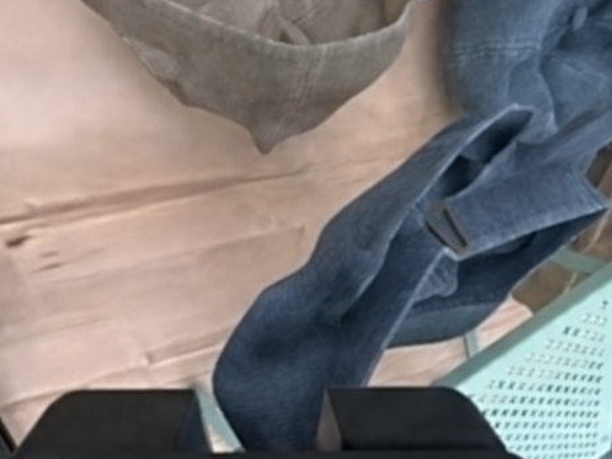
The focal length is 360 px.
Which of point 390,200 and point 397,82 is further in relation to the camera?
point 397,82

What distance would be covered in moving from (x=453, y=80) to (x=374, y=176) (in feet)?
0.288

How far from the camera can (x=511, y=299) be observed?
1.562ft

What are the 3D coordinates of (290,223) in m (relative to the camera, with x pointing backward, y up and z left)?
(-0.314, 0.002, 0.015)

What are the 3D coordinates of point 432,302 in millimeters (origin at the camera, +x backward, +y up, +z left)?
(-252, -52, -84)

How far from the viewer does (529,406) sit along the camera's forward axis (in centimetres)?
26.6

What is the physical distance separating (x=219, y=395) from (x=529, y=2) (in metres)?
0.311

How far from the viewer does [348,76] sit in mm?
191

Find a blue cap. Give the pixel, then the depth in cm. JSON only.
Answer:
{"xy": [437, 278], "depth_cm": 14.9}

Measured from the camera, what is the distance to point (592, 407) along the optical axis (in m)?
0.309

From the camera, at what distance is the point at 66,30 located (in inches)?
8.52

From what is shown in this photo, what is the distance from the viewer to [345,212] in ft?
0.332

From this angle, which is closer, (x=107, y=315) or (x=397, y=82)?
(x=107, y=315)

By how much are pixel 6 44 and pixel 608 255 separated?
0.596 m

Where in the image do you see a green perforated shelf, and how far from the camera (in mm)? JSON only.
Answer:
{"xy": [525, 335], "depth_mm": 238}

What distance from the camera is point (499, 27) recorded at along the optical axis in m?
0.281

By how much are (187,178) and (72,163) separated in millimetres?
76

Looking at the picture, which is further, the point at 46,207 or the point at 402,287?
the point at 46,207

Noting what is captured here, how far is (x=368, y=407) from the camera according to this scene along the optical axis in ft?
0.146
